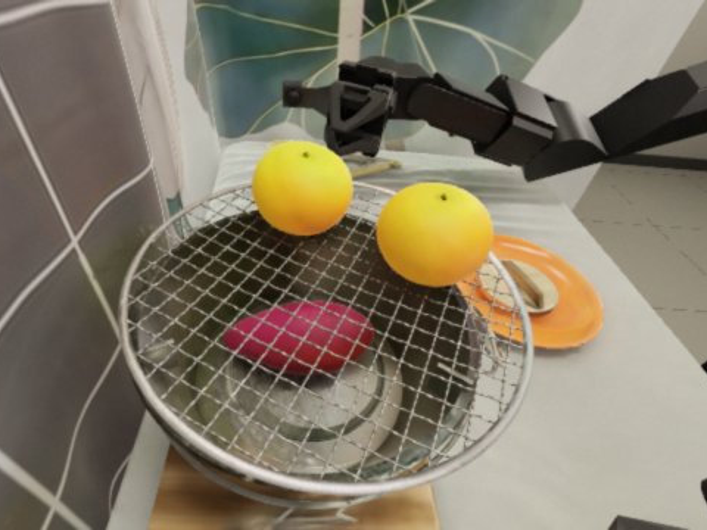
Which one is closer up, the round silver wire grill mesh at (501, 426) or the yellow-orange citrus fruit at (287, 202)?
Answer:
The round silver wire grill mesh
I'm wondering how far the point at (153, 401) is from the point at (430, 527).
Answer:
Approximately 22.7 cm
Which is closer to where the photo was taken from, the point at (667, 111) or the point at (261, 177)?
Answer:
The point at (261, 177)
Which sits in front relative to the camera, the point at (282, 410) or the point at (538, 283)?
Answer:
The point at (282, 410)
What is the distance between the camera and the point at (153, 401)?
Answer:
Approximately 17.9 cm
